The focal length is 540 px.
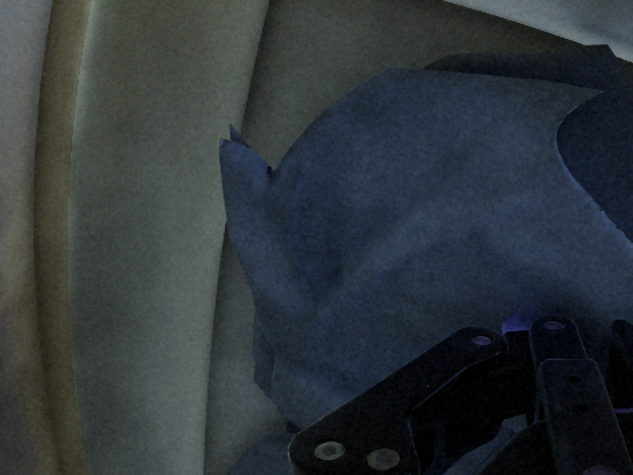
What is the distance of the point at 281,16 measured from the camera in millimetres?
233

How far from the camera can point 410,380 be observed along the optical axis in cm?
10.7

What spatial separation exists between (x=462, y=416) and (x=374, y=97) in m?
0.09

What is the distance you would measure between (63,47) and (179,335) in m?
0.15

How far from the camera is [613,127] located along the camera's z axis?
166 millimetres

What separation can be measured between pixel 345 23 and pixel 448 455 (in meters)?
0.19

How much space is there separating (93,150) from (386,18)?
14.8 cm

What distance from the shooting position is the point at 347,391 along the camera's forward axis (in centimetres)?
20.8

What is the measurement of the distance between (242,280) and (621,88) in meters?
0.20

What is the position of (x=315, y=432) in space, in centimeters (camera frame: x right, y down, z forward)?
(-0.1, 3.6, 9.5)

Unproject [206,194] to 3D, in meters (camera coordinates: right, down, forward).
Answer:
(-0.048, -0.018, 0.232)

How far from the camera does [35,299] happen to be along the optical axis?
14.0 centimetres

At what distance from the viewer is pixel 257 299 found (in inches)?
8.70

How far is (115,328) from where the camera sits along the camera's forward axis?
0.560ft

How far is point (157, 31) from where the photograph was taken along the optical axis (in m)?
0.14

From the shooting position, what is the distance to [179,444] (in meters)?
0.27

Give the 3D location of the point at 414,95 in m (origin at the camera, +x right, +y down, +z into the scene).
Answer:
(0.028, -0.041, 0.151)
